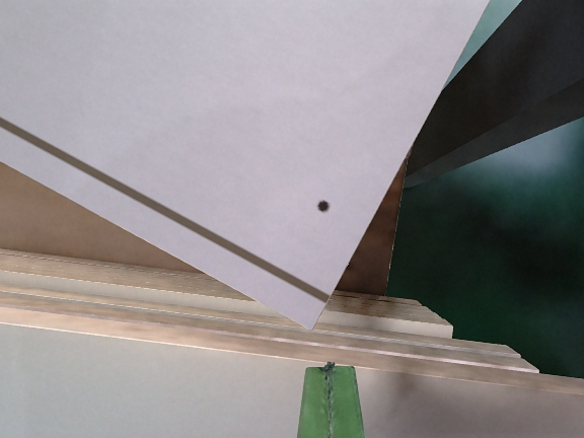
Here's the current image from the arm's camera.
<question>Please compute the straight-line distance between the spot at x=420, y=266 and the spot at x=530, y=320. Give it in centimetres. Leave out the unit.</question>
<answer>50.5</answer>
<question>Can you tell if the spot at x=420, y=266 is more than 40 cm away from the camera? True or false?</question>
<answer>True</answer>
<question>ok so the spot at x=26, y=244 and the spot at x=544, y=3, which one is further away from the camera in this shot</question>
<answer>spot at x=26, y=244</answer>
<question>How much farther into the scene does the spot at x=530, y=320 lie than the spot at x=441, y=60, in centimetres? Leave out the unit.</question>
<answer>80.2</answer>
<question>What's the z-distance of the spot at x=100, y=325 from the camera, in centimetres? Leave out the unit.</question>
<answer>16.8</answer>
<question>Give the depth of the spot at x=419, y=140 relative to the camera. Give it in centimetres. Leave out the unit.</question>
<answer>58.2</answer>
<question>Distance, the spot at x=544, y=3 to the spot at x=26, y=244, in centimetres? Leave out the unit.</question>
<answer>64.8</answer>
